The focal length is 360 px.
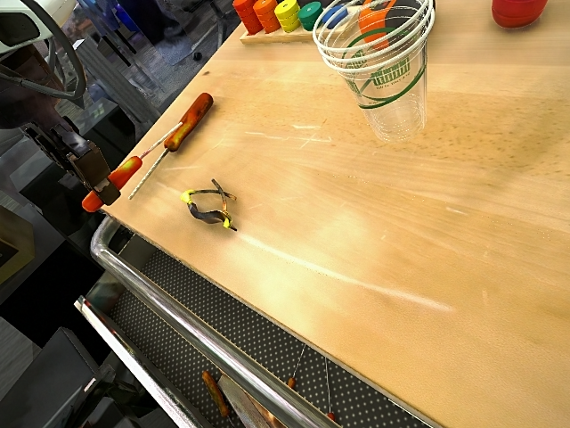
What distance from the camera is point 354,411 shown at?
1.209 feet

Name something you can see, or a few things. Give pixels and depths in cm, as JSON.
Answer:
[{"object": "red screwdriver", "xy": [134, 166], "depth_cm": 44.4}, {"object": "clear cup", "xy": [403, 112], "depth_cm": 33.2}, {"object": "yellow disc", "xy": [289, 11], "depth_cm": 54.8}, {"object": "orange disc", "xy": [262, 8], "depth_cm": 56.7}]

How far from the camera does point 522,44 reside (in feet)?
1.217

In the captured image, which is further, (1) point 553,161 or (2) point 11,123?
(2) point 11,123

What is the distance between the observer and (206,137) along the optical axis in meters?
0.536

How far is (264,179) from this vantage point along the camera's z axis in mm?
430

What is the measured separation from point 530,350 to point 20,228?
1.537 m

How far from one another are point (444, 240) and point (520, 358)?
0.319ft

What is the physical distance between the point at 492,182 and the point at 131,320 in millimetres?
531

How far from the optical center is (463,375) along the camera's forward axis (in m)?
0.241

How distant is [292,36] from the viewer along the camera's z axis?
1.849 ft

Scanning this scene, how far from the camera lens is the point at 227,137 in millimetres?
511

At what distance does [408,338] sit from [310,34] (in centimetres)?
45.3

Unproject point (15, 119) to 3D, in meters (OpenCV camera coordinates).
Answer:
(-0.233, -0.082, 0.316)

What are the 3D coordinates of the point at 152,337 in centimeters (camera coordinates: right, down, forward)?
(-19.4, 18.1, 53.6)

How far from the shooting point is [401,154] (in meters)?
0.362

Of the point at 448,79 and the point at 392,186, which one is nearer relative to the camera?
the point at 392,186

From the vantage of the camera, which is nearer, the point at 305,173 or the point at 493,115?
the point at 493,115
